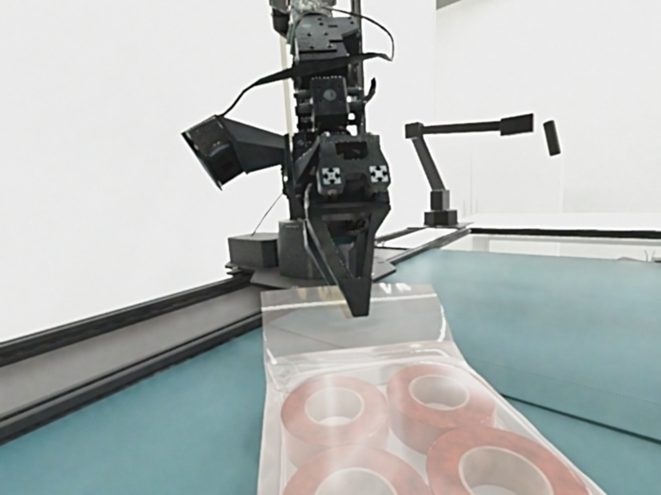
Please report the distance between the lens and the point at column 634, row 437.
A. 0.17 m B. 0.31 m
A. 0.17 m
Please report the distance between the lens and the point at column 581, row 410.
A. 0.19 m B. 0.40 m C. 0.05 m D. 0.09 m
A. 0.19 m
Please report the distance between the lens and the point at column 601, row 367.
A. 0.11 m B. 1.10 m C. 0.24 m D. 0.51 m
C. 0.24 m
